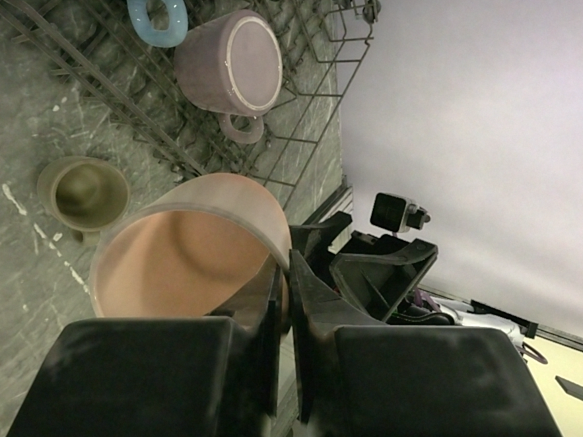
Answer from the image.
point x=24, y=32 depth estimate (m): 0.187
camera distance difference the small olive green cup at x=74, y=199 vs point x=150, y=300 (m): 0.125
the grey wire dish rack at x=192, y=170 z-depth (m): 0.299
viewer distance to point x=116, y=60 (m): 0.275
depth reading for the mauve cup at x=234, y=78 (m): 0.297
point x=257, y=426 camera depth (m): 0.064
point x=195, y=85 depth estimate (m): 0.314
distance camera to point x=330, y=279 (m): 0.306
